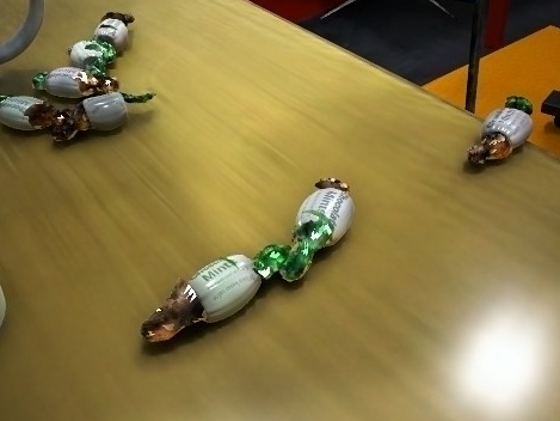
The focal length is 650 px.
Estimate the distance between the camera and the wrapped mint at pixel 81,56.
A. 62.0 centimeters
B. 99.9 centimeters
C. 23.9 centimeters
D. 38.5 centimeters

D

If I drew a straight line from the spot at pixel 260,284 to the wrapped mint at pixel 81,56, how long would it be?
A. 10.5 centimeters
B. 14.8 centimeters
C. 7.4 centimeters
D. 21.0 centimeters

D

What's the camera's distance to the spot at pixel 360,183?
A. 29.2 centimeters
B. 47.0 centimeters
C. 75.6 centimeters
D. 121.5 centimeters

A

I'm trying to tell which is farther from the camera, the spot at pixel 307,41 or the spot at pixel 133,238.
A. the spot at pixel 133,238
B. the spot at pixel 307,41

B

Which is farther from the spot the photo was taken from, the spot at pixel 494,34 or the spot at pixel 228,353?
A. the spot at pixel 494,34
B. the spot at pixel 228,353

A

For this image, determine the depth of the spot at pixel 82,360.
A. 45.5 centimeters
B. 22.7 centimeters
C. 91.2 centimeters
D. 182.7 centimeters

B

what's the real distance the spot at pixel 360,183 to the spot at pixel 228,353
A. 3.2 centimeters
B. 10.6 centimeters
C. 5.8 centimeters
D. 1.7 centimeters

B

Camera distance of the spot at pixel 260,284?
A. 24.8 centimeters
B. 13.6 centimeters

A

